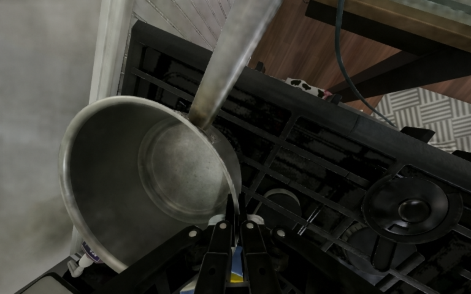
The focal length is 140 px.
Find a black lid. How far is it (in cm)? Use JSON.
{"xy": [412, 218], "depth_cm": 17.9}
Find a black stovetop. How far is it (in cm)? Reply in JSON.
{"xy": [316, 106], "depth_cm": 18.8}
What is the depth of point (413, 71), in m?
0.31
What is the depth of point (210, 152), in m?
0.20
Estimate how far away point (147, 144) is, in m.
0.21
